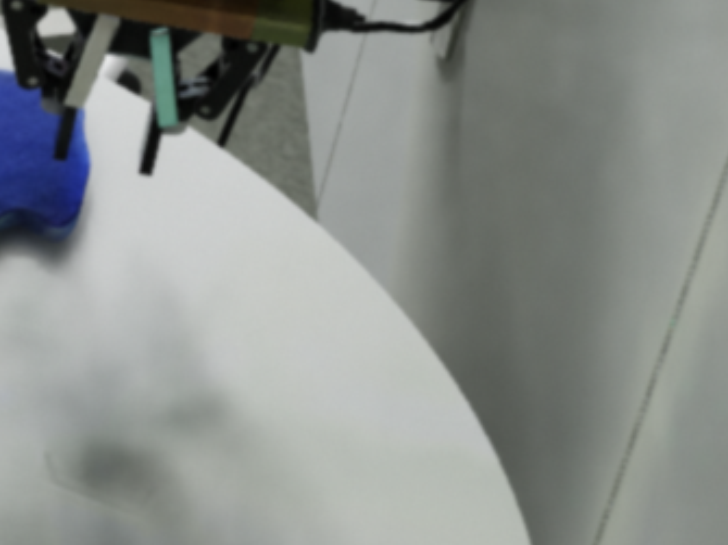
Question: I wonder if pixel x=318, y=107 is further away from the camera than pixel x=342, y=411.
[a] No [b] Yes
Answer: [b]

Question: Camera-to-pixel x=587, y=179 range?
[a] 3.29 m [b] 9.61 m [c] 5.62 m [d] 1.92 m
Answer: [a]

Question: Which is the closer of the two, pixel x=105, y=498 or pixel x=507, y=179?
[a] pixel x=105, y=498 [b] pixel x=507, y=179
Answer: [a]

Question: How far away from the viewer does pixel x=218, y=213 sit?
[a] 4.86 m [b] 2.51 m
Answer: [b]

